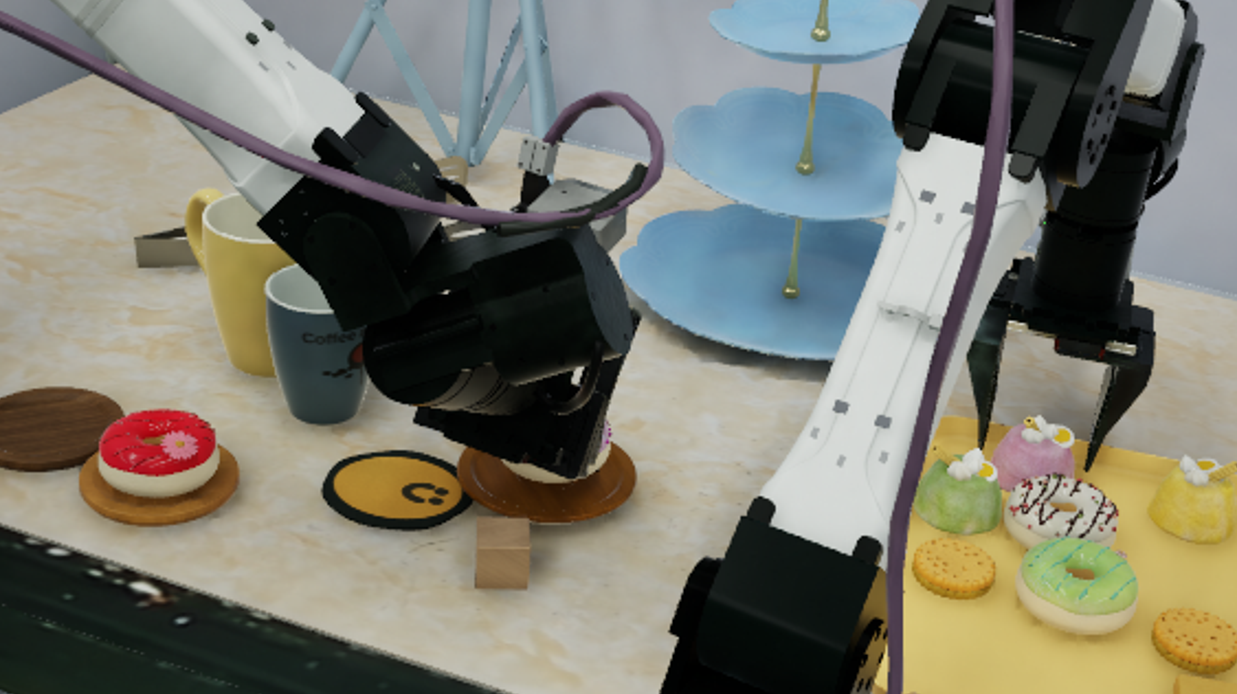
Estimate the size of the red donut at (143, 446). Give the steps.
True span ≈ 6.6 cm
Edges: (99, 453), (219, 453)
Span in the image = 219 − 99 = 120 px
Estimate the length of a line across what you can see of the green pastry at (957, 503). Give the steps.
True span ≈ 5.0 cm
Edges: (955, 533), (963, 454)
Span in the image = √((963 − 955)² + (533 − 454)²) = 79 px
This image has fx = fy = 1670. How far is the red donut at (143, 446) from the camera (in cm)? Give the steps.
Distance from the camera = focal length × true span / span in the image = 1670 × 6.6 / 120 = 91.8 cm
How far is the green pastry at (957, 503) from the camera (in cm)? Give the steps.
Distance from the camera = focal length × true span / span in the image = 1670 × 5.0 / 79 = 105.7 cm
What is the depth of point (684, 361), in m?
1.183
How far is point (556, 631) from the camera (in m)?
0.908
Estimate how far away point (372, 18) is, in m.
1.345
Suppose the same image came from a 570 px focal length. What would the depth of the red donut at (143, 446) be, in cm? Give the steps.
Distance from the camera = focal length × true span / span in the image = 570 × 6.6 / 120 = 31.4 cm
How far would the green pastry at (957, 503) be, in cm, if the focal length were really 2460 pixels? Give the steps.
Distance from the camera = focal length × true span / span in the image = 2460 × 5.0 / 79 = 155.7 cm
